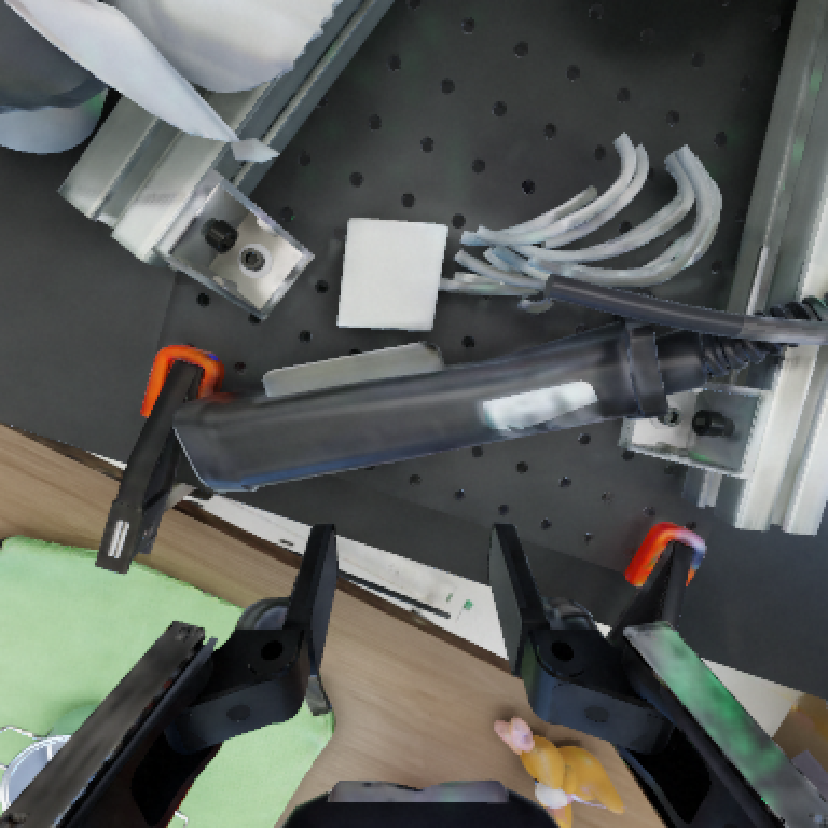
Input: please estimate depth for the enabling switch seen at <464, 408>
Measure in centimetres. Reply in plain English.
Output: Roughly 16.6 centimetres.
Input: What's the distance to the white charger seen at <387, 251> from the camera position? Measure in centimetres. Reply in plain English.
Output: 18.2 centimetres or so.
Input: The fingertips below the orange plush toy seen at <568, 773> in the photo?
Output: Nope.
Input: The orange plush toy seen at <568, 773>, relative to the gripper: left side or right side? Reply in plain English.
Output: Going by the photo, right.
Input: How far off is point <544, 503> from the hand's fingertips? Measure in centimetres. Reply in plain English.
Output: Point <544, 503> is 11.2 centimetres away.
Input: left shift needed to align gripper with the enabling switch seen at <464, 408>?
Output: Nope
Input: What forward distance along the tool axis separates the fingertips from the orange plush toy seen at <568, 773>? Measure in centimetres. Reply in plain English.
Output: 4.6 centimetres or so.
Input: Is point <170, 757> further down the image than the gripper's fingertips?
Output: Yep.
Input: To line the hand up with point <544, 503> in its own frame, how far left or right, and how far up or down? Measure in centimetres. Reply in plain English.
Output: Shift 7.3 centimetres to the right and 4.0 centimetres down.
